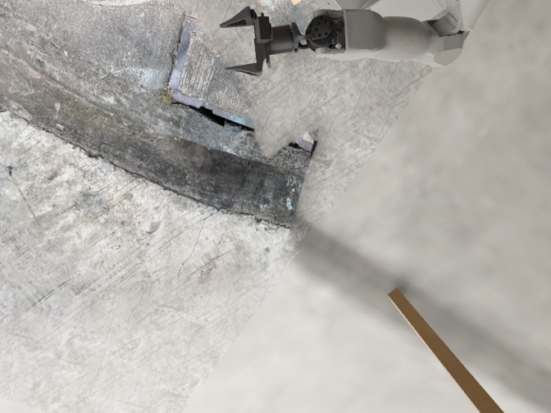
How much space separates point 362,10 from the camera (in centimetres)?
75.9

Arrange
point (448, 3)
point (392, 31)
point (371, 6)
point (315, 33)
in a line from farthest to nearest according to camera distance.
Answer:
point (371, 6)
point (448, 3)
point (392, 31)
point (315, 33)

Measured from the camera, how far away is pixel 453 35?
3.018 ft

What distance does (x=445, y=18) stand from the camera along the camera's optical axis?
92.5 centimetres

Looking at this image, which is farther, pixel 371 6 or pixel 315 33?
pixel 371 6

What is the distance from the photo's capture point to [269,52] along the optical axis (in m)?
0.760

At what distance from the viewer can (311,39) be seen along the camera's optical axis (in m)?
0.737

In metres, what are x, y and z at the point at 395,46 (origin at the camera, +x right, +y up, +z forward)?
(0.288, 0.386, 0.834)

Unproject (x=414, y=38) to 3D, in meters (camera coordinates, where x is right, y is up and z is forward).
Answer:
(0.338, 0.412, 0.849)

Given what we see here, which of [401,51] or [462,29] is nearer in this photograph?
[401,51]

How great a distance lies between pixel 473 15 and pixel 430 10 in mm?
609

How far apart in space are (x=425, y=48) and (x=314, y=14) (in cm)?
33.6

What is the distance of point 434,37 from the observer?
896mm

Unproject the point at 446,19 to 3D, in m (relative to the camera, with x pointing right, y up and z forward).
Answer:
(0.453, 0.498, 0.924)

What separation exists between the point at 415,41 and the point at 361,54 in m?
0.164

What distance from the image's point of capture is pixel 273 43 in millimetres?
743

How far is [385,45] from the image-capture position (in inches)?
32.19

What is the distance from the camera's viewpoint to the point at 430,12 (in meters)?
1.378

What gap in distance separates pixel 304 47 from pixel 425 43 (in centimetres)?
32.2

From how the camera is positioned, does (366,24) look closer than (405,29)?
Yes

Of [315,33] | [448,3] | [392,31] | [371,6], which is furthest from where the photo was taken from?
[371,6]

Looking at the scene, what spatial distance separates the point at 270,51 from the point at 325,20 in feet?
0.425

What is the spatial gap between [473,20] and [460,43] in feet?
0.216
